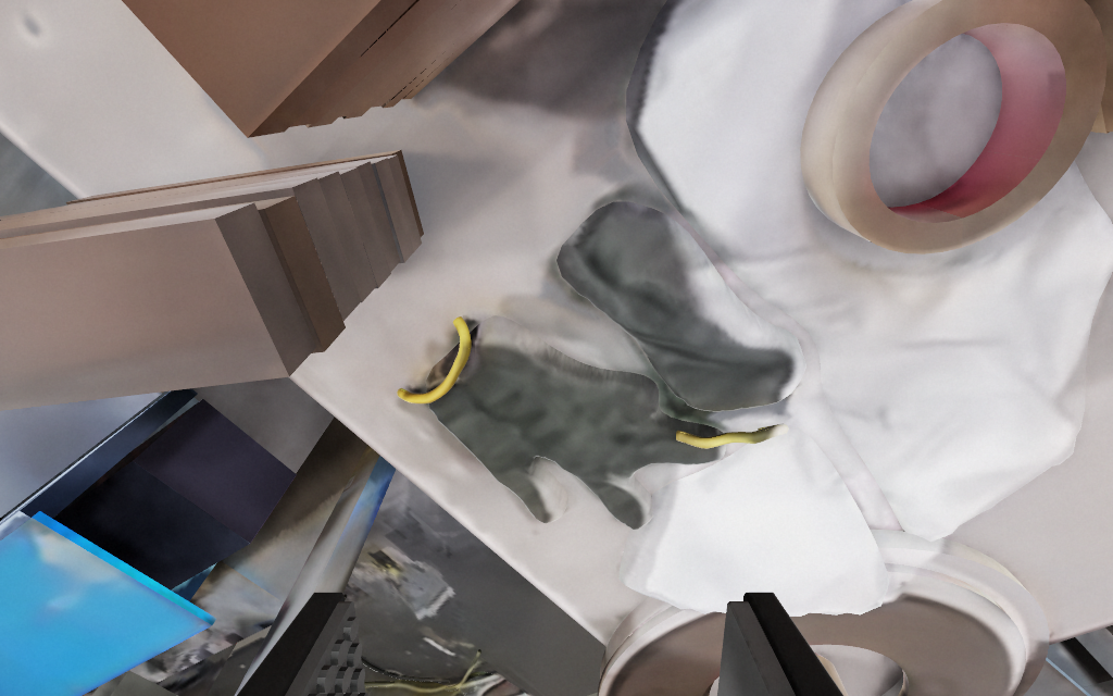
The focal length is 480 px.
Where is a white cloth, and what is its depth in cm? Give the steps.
Pixel: (768, 508)
Edge pixels: (662, 601), (856, 503)
Size in the image = sqrt((856 - 662)^2 + (601 - 503)^2) = 217 px
True size: about 16.6 cm
Distance = focal length * true size / size in the image = 480 * 16.6 / 217 = 36.7 cm
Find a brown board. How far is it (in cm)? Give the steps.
Pixel: (198, 300)
Edge pixels: (139, 219), (159, 392)
Size in the image = sqrt((159 - 139)^2 + (392 - 219)^2) = 174 px
True size: about 4.8 cm
Distance = focal length * true size / size in the image = 480 * 4.8 / 174 = 13.2 cm
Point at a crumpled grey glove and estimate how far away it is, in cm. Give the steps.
Pixel: (649, 288)
Edge pixels: (644, 351), (719, 274)
Size in the image = sqrt((719 - 644)^2 + (351 - 274)^2) = 107 px
True size: about 6.2 cm
Distance = focal length * true size / size in the image = 480 * 6.2 / 107 = 27.8 cm
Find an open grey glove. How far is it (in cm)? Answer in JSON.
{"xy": [525, 404], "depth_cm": 31.8}
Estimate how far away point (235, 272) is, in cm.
12.2
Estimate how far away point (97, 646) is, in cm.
26.7
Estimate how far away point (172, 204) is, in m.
0.149
